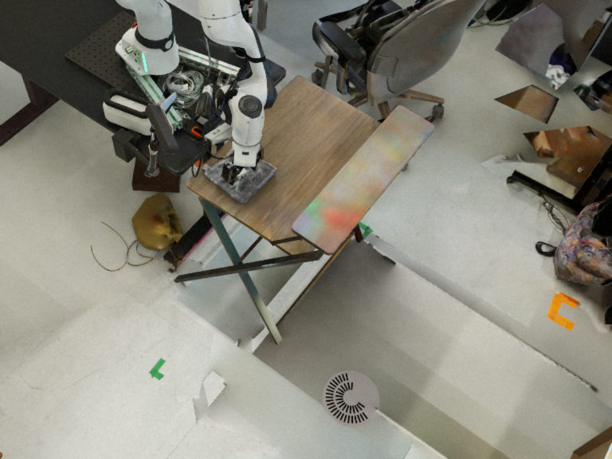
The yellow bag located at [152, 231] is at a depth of 9.4 ft.
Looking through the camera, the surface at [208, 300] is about 9.2 ft away.
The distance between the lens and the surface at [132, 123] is 7.5 ft.
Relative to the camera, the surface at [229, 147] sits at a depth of 7.7 ft.
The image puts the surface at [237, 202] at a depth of 7.3 ft.
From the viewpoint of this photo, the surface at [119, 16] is 8.5 ft away.
